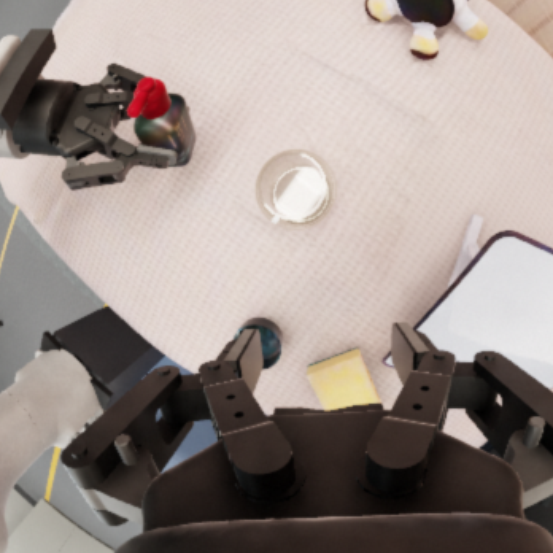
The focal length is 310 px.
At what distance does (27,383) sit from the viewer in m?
0.35

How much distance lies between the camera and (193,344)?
40.4cm

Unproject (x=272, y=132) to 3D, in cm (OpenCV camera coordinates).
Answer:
(-0.9, -16.8, 33.4)

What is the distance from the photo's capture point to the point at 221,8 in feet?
1.00

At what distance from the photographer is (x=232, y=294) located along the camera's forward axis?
0.38 metres

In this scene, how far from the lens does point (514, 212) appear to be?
1.003ft

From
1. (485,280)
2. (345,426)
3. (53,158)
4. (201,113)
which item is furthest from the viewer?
(53,158)

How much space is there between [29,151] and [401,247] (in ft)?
1.37

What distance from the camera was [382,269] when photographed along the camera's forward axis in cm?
34.8

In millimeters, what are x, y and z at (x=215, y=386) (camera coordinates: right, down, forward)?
(-19, 32, 85)

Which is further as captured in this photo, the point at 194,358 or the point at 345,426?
the point at 194,358

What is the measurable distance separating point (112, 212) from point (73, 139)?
6.84 inches

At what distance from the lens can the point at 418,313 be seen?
1.155 feet

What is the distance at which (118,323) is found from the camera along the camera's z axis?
0.60 meters

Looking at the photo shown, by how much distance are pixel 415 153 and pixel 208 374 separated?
33.3cm

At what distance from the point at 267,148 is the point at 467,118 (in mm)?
255

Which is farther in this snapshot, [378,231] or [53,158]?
[53,158]
